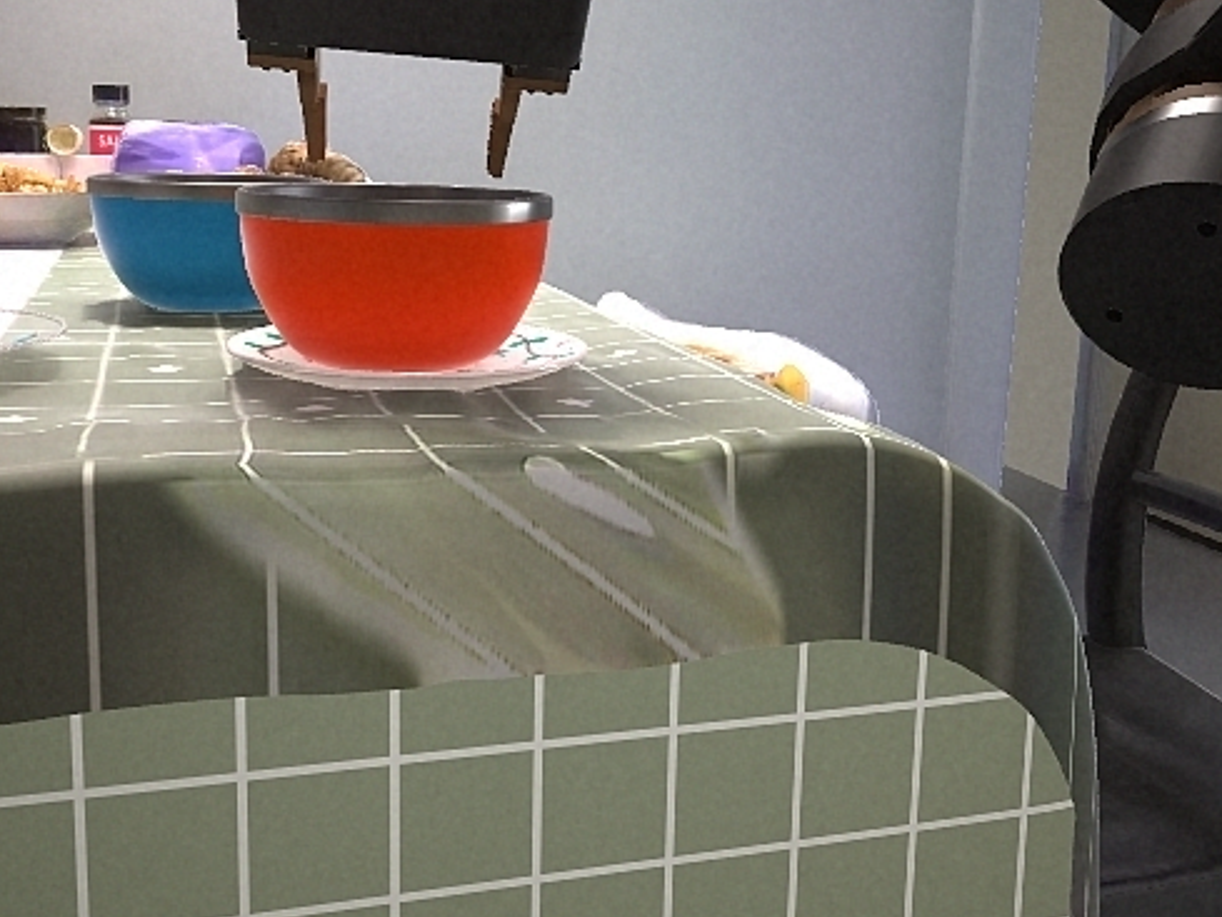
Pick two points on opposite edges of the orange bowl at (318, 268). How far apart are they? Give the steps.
Physical span ~ 10.8 cm
Edge pixels: (249, 277), (539, 277)
Span in the image = 539 - 249 = 290 px
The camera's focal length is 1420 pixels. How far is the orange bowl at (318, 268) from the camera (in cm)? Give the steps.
Distance from the camera = focal length * physical span / span in the image = 1420 * 10.8 / 290 = 52.9 cm
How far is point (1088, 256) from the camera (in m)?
0.342
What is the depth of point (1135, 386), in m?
1.108
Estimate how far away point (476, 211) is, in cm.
51.0
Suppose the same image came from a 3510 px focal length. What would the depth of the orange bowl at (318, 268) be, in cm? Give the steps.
Distance from the camera = focal length * physical span / span in the image = 3510 * 10.8 / 290 = 130.7 cm
